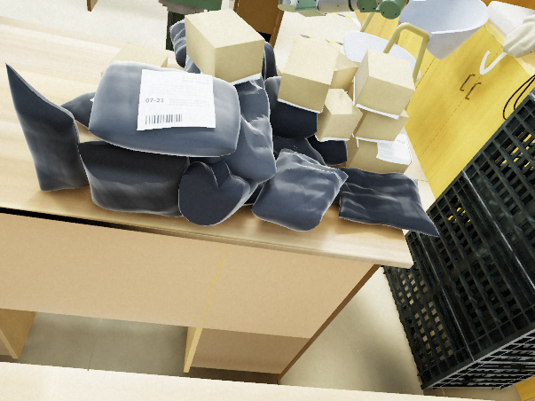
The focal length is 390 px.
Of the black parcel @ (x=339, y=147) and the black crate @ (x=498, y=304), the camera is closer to the black parcel.
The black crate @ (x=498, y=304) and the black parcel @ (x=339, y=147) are 0.691 metres apart.
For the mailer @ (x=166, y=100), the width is 0.203 metres.
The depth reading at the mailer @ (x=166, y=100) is 0.529 metres.
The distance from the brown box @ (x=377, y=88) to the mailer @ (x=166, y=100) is 0.416 metres.
